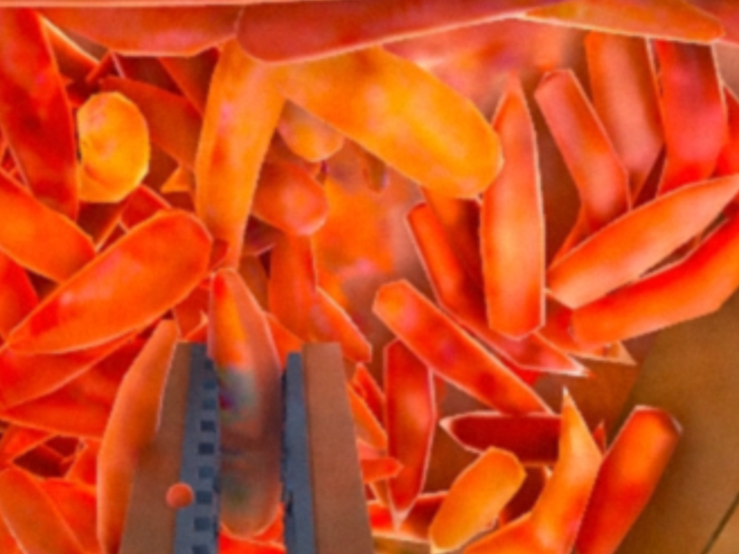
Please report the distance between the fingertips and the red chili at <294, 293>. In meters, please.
About 0.029 m.
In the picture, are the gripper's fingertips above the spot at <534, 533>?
Yes.
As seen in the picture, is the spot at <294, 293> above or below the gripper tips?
Above.
